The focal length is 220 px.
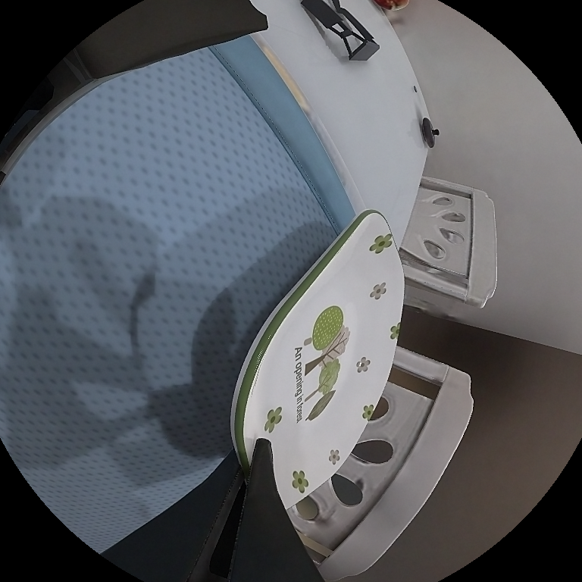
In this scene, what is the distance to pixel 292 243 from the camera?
131 mm

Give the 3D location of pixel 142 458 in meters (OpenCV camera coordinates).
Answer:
(-0.081, 0.091, 0.079)

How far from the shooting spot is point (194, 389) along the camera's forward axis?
0.10 m

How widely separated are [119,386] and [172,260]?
0.06 m

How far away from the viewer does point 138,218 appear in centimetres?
7.0

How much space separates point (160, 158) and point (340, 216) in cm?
12.6

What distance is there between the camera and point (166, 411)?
0.294 feet

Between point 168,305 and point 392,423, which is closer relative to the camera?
point 168,305

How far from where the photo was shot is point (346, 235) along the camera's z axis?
80mm

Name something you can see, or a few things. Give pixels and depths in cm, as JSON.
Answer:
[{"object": "hexagonal white tree plate", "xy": [351, 310], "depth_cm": 16.5}, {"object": "chair", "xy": [408, 472], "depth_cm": 19.2}]

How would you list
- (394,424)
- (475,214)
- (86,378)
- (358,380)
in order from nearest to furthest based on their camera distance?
1. (86,378)
2. (358,380)
3. (394,424)
4. (475,214)

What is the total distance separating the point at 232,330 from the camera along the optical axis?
0.11 m

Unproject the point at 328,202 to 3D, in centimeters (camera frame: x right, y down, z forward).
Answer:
(2.6, -6.1, 14.6)

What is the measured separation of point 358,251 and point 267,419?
0.355 ft

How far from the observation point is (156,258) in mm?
79

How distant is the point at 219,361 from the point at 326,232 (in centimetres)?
10.8

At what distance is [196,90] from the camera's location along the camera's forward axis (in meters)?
0.07

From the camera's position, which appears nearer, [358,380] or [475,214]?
[358,380]
